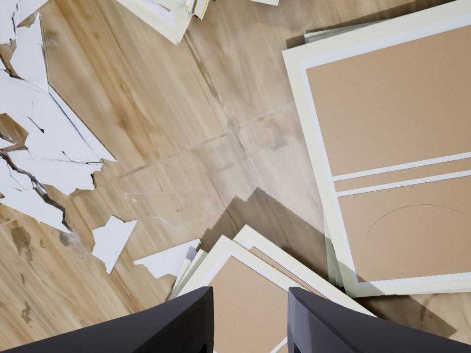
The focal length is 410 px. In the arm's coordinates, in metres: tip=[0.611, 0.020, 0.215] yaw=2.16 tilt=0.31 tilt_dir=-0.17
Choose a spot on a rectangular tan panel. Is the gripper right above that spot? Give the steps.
Rectangular tan panel: at (423, 240)
Where the gripper would land: (321, 79)
Error right in the picture ≈ 0.105 m
Error up in the picture ≈ -0.147 m
Picture right, in the arm's axes = (cos(yaw), sin(yaw)) = (cos(2.16), sin(2.16)) = (-0.556, 0.831)
Picture up, in the arm's axes = (-sin(yaw), cos(yaw)) = (-0.831, -0.556)
Move = error right · picture right + error up · picture up = 0.105 · (-0.556, 0.831) + (-0.147) · (-0.831, -0.556) = (0.064, 0.169) m
Goal = tip + move = (0.611, 0.020) + (0.064, 0.169) = (0.675, 0.189) m
Distance to move = √(0.064² + 0.169²) = 0.181 m
Lined up (within 0.02 m)? 0.181 ≥ 0.02, so no
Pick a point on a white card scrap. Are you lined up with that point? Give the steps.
White card scrap: at (116, 231)
Where the gripper would land: (321, 79)
Error right in the picture ≈ -0.228 m
Error up in the picture ≈ -0.192 m
Picture right, in the arm's axes = (cos(yaw), sin(yaw)) = (cos(2.16), sin(2.16)) = (-0.556, 0.831)
Picture up, in the arm's axes = (-sin(yaw), cos(yaw)) = (-0.831, -0.556)
Move = error right · picture right + error up · picture up = -0.228 · (-0.556, 0.831) + (-0.192) · (-0.831, -0.556) = (0.286, -0.083) m
Goal = tip + move = (0.611, 0.020) + (0.286, -0.083) = (0.897, -0.063) m
Distance to move = √(0.286² + (-0.083)²) = 0.298 m
Lined up (within 0.02 m)? 0.298 ≥ 0.02, so no
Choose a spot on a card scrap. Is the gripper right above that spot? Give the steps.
Card scrap: at (68, 171)
Where the gripper would land: (321, 79)
Error right in the picture ≈ -0.273 m
Error up in the picture ≈ -0.117 m
Picture right, in the arm's axes = (cos(yaw), sin(yaw)) = (cos(2.16), sin(2.16)) = (-0.556, 0.831)
Picture up, in the arm's axes = (-sin(yaw), cos(yaw)) = (-0.831, -0.556)
Move = error right · picture right + error up · picture up = -0.273 · (-0.556, 0.831) + (-0.117) · (-0.831, -0.556) = (0.249, -0.162) m
Goal = tip + move = (0.611, 0.020) + (0.249, -0.162) = (0.860, -0.142) m
Distance to move = √(0.249² + (-0.162)²) = 0.297 m
Lined up (within 0.02 m)? 0.297 ≥ 0.02, so no
